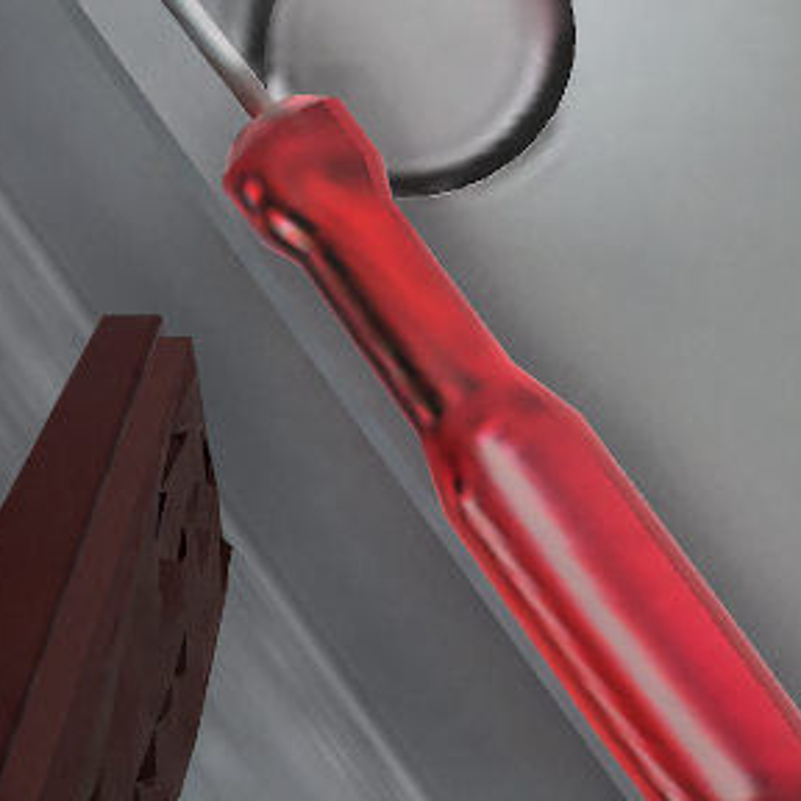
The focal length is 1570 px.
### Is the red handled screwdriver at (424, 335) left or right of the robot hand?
left

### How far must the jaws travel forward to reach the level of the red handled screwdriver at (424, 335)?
approximately 0.9 centimetres

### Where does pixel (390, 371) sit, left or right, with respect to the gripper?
left

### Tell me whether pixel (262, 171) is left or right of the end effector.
left

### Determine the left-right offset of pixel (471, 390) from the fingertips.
0.7 centimetres to the left

